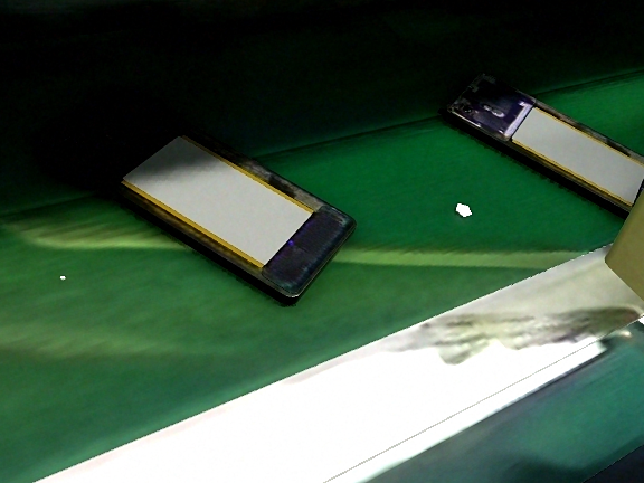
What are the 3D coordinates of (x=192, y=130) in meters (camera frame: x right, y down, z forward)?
(-0.074, -0.064, 0.470)

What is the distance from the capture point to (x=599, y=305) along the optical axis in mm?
446

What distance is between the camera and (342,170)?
19.58 inches

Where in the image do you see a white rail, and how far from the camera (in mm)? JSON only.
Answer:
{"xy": [300, 423], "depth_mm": 338}

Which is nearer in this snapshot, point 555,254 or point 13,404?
point 13,404

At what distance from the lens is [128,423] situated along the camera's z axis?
337 mm

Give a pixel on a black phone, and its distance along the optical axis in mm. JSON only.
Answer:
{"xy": [271, 247], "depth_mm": 420}

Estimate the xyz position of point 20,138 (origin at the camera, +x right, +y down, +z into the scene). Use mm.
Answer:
(-162, -56, 438)

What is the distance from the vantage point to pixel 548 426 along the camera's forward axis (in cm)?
38.1

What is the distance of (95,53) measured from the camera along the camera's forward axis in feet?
1.676

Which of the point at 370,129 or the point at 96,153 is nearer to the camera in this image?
the point at 96,153

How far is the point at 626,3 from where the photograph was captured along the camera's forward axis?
81.1cm

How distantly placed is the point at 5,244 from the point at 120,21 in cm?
20.7

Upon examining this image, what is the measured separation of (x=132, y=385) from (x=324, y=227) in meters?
0.142

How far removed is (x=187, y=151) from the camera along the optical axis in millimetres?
454

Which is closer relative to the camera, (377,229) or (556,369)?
(556,369)

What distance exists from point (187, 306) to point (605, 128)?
15.01 inches

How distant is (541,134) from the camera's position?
573 mm

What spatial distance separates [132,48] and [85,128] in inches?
4.04
